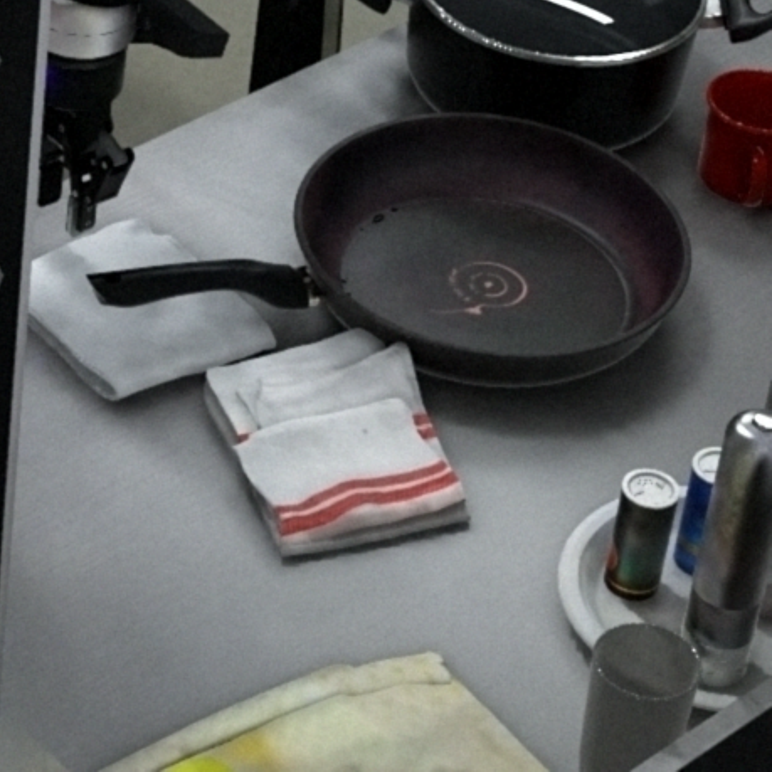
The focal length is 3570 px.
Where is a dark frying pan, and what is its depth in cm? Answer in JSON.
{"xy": [493, 243], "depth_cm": 286.1}
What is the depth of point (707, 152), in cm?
293.3
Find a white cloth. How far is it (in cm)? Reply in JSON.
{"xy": [364, 475], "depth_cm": 258.6}
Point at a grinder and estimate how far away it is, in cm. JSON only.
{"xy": [729, 660], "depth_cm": 245.3}
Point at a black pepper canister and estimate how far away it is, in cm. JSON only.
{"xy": [646, 544], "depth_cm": 249.9}
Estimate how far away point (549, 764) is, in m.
2.399
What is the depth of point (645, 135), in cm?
297.7
